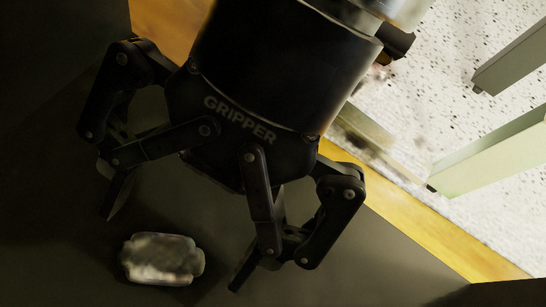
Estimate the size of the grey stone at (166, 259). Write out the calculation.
Real size ≈ 5.4 cm
Endpoints: (117, 255), (205, 263)
Size in pixels = √((205 - 117)² + (263 - 255)²) = 88 px
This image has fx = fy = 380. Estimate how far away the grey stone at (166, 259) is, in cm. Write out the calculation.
Distance from the camera = focal length · real size / size in pixels = 380 · 5.4 / 88 = 23.3 cm
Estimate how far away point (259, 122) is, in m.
0.18
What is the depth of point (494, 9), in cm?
164.7
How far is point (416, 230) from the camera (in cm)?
115.2
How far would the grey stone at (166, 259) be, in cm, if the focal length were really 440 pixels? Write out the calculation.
Distance from the camera = focal length · real size / size in pixels = 440 · 5.4 / 88 = 27.0 cm
